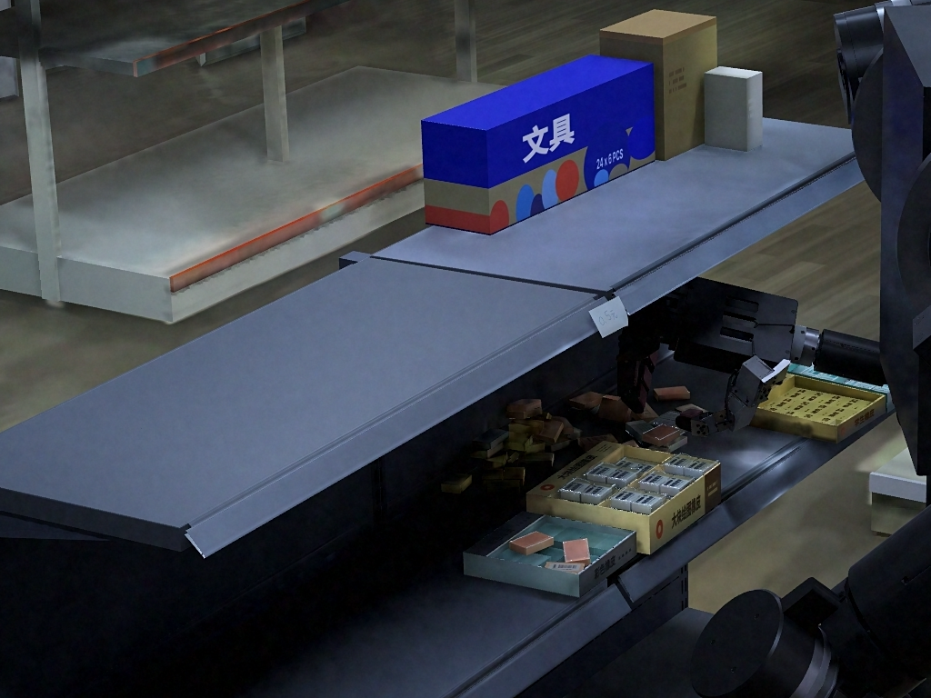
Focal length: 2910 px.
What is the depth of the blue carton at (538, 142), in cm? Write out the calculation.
Real size ≈ 15.1 cm
Opposite edges: (516, 83), (562, 203)
Size in pixels = √((562 − 516)² + (203 − 83)²) = 129 px
Distance = focal length × real size / size in pixels = 2910 × 15.1 / 129 = 340.6 cm
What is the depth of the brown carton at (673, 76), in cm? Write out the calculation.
Real size ≈ 17.3 cm
Opposite edges: (649, 11), (699, 145)
Size in pixels = √((699 − 649)² + (145 − 11)²) = 143 px
Distance = focal length × real size / size in pixels = 2910 × 17.3 / 143 = 352.0 cm
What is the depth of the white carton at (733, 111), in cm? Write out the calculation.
Real size ≈ 9.8 cm
Opposite edges: (732, 68), (734, 149)
Size in pixels = √((734 − 732)² + (149 − 68)²) = 81 px
Distance = focal length × real size / size in pixels = 2910 × 9.8 / 81 = 352.1 cm
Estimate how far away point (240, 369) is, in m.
2.838
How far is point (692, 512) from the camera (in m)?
3.241
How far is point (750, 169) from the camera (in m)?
3.432
